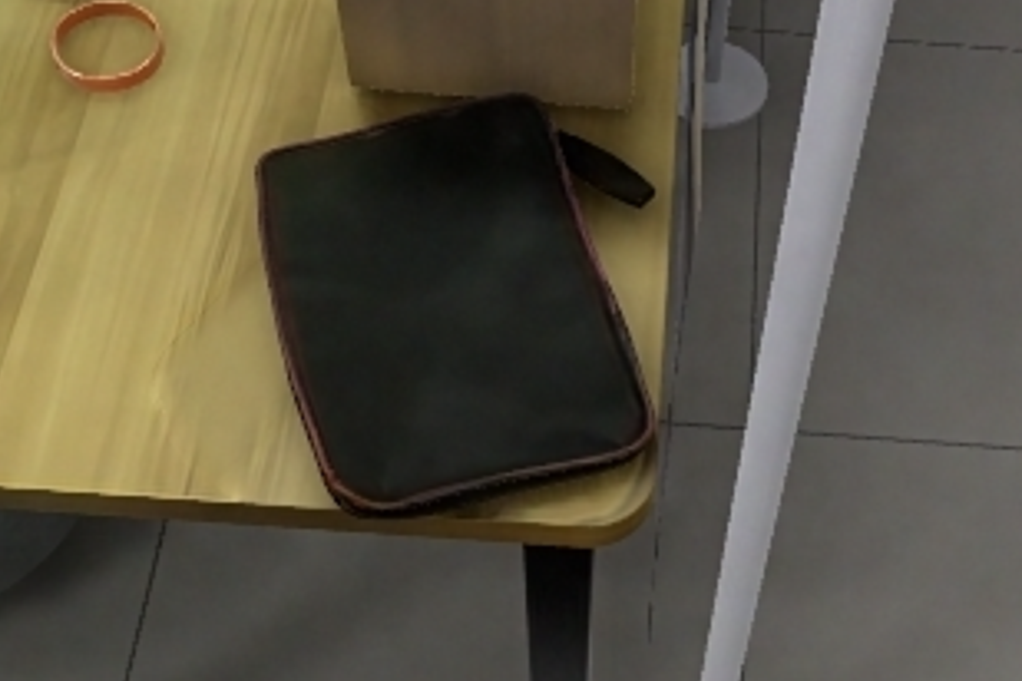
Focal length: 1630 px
1. need width of the black case located at (481,259)
Roughly is fine.
18 cm.
2. What's the z-distance of the black case located at (481,259) from the camera? Roughly is fine.
92 cm.
